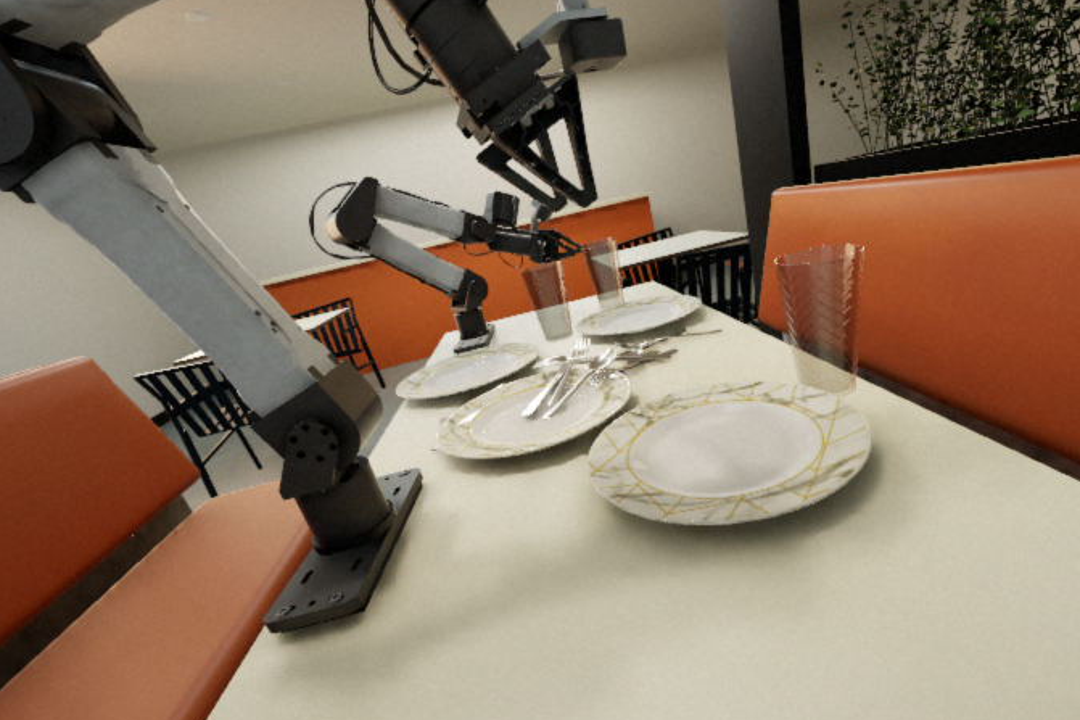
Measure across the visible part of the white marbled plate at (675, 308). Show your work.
Real size ≈ 25.3 cm
Edges: (576, 331), (700, 300)
Size in the image = sqrt((700 - 576)^2 + (331 - 300)^2) = 128 px
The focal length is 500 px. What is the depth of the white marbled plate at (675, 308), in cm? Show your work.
Distance = focal length * real size / size in the image = 500 * 25.3 / 128 = 98.8 cm
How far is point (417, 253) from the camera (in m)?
1.01
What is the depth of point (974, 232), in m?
0.82
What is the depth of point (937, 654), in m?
0.25
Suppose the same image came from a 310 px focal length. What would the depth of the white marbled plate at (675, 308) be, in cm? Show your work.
Distance = focal length * real size / size in the image = 310 * 25.3 / 128 = 61.3 cm
